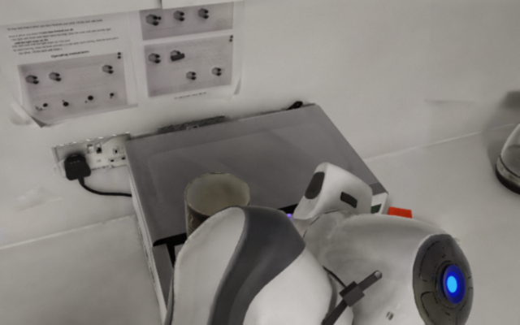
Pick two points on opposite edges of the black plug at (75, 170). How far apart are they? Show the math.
Physical size ≈ 4.8 cm
Edge pixels: (65, 173), (90, 168)
Size in the image = √((90 - 65)² + (173 - 168)²) = 25 px
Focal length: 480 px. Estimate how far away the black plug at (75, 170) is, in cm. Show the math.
Distance = focal length × physical size / size in the image = 480 × 4.8 / 25 = 92.2 cm
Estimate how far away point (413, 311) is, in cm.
31.7
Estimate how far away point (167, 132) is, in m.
1.011
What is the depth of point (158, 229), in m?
0.788
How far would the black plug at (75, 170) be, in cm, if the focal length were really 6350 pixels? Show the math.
Distance = focal length × physical size / size in the image = 6350 × 4.8 / 25 = 1219.2 cm
